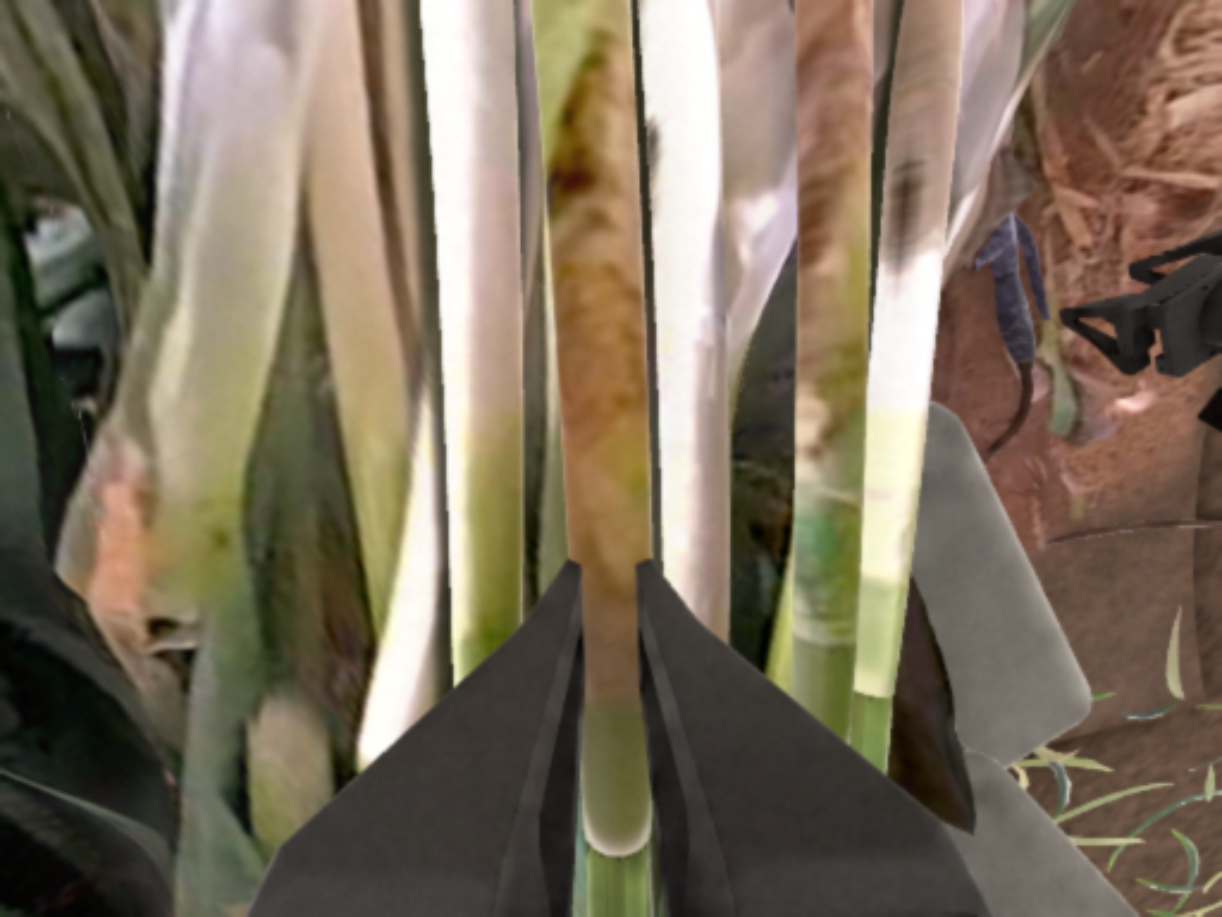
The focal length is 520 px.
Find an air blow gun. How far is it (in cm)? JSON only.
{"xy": [1001, 261], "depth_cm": 52.4}
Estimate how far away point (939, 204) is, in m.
0.168
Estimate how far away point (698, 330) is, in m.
0.132
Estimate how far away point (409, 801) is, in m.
0.047
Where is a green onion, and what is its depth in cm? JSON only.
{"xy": [483, 282], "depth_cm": 11.6}
